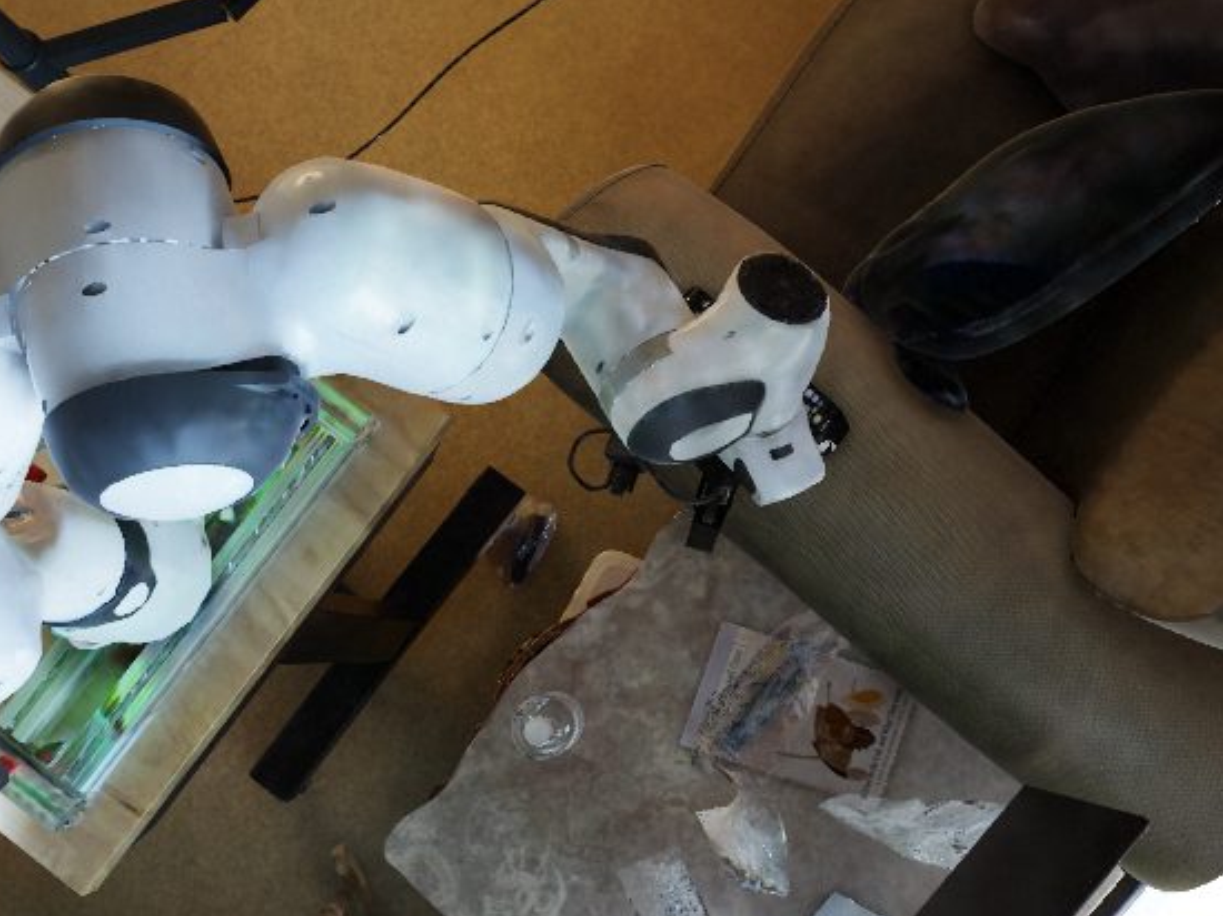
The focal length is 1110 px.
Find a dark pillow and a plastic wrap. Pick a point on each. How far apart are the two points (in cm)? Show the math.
Dark pillow: at (943, 274), depth ~ 110.6 cm
Plastic wrap: at (741, 843), depth ~ 118.6 cm
Offset across the image ~ 61.4 cm
Depth offset = 118.6 - 110.6 = 8.0 cm
Total distance = sqrt(offset across the image**2 + depth offset**2) = sqrt(61.4**2 + 8.0**2) = 61.9 cm
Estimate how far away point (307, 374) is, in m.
0.562
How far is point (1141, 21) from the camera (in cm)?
125.5
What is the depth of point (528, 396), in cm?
184.6
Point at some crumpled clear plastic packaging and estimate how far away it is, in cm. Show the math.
Position in the image: (746, 725)
Opposite edges: (731, 678), (806, 724)
Span in the image = sqrt((806 - 731)**2 + (724 - 678)**2) = 88 px
Real span ~ 9.9 cm
Distance = focal length * real span / span in the image = 1110 * 9.9 / 88 = 124.9 cm
